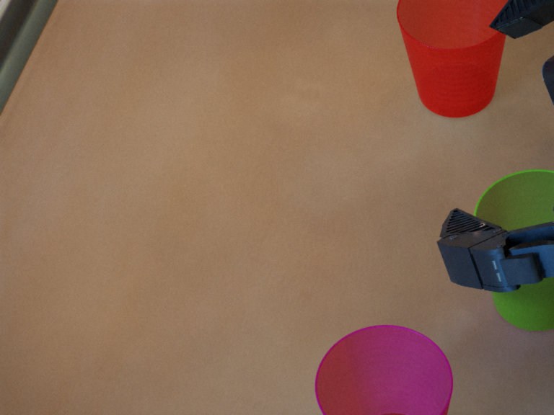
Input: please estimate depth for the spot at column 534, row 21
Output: About 93.0 cm
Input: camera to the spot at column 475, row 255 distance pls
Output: About 76.6 cm
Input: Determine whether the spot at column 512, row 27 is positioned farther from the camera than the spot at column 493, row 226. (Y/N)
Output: Y
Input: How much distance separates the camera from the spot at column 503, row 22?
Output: About 93.0 cm
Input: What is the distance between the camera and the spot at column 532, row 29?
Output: About 94.1 cm
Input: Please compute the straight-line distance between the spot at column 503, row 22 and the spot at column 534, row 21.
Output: About 2.0 cm
